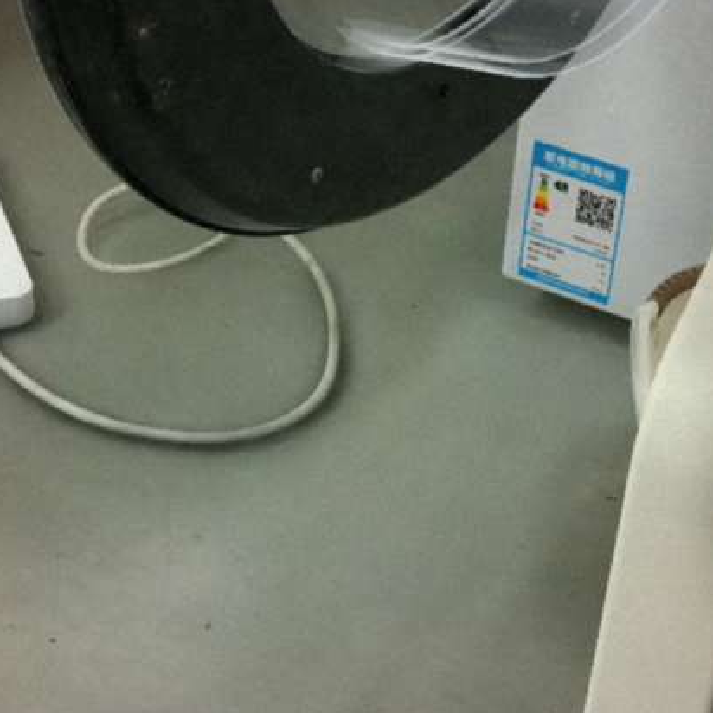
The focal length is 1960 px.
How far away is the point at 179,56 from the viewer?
81.1 centimetres

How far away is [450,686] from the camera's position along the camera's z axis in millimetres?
1073

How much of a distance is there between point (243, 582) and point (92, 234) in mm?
376

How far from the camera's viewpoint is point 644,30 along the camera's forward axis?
1.19 meters

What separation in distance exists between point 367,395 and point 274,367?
2.63 inches

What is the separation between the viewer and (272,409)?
1.26 m

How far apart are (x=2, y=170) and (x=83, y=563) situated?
1.440 feet

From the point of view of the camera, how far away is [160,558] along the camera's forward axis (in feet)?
3.74

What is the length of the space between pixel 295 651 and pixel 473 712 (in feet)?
0.34

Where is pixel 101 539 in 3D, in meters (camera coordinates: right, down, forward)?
(-0.151, 0.108, 1.151)

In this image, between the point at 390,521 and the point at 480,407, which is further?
the point at 480,407

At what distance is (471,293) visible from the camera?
4.515 ft

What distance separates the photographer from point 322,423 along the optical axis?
4.103 ft

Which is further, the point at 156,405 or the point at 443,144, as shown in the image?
the point at 156,405

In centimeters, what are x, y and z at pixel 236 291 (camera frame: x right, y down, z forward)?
(-8.4, -4.5, 136.1)

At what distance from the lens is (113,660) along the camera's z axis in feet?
3.52

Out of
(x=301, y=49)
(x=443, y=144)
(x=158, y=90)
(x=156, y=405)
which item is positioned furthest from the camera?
(x=156, y=405)
